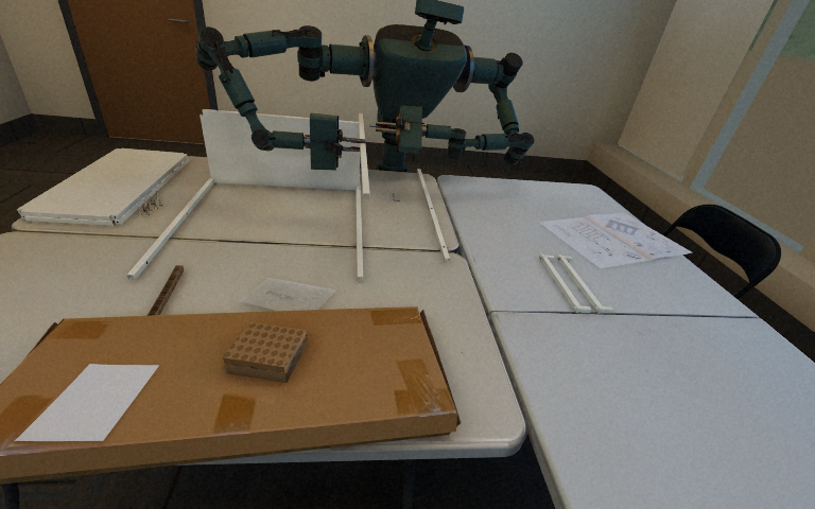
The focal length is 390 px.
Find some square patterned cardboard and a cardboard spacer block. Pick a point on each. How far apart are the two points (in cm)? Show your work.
Square patterned cardboard: pixel (280, 341), depth ≈ 68.4 cm
Cardboard spacer block: pixel (231, 368), depth ≈ 64.6 cm
Gap in the image plane ≈ 7.7 cm
Depth gap = 68.4 - 64.6 = 3.8 cm
Total distance = sqrt(gap in the image plane^2 + depth gap^2) = sqrt(7.7^2 + 3.8^2) = 8.6 cm
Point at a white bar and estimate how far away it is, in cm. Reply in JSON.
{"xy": [570, 296], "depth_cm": 101.9}
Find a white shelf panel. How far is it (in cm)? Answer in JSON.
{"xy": [122, 189], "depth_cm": 119.8}
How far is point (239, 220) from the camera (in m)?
1.181
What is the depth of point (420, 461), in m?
1.377
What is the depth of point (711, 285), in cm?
116.5
